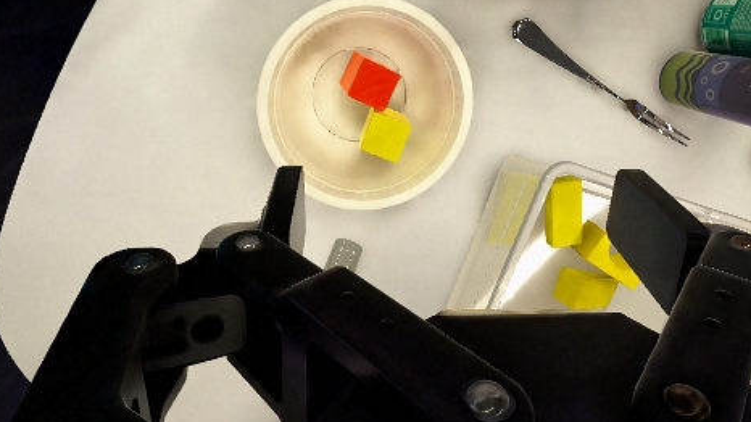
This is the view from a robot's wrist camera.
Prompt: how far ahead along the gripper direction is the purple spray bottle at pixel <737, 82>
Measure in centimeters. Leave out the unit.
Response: 23.6

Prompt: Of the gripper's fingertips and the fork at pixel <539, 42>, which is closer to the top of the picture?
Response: The fork at pixel <539, 42>.

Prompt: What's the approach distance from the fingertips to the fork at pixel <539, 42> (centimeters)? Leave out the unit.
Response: 31.2

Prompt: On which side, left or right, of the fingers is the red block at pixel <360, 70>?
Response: left

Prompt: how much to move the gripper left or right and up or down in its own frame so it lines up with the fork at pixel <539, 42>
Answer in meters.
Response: right: 0.124, down: 0.028

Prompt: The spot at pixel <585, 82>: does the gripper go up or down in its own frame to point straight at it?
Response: down

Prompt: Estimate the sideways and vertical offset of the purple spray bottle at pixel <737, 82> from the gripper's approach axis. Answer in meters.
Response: right: 0.250, down: 0.043

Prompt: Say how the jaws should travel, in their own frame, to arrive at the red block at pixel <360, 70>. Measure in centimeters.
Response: left: 2.6, down: 2.7, forward: 22.7

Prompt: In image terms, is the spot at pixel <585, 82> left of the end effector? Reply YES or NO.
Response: NO.

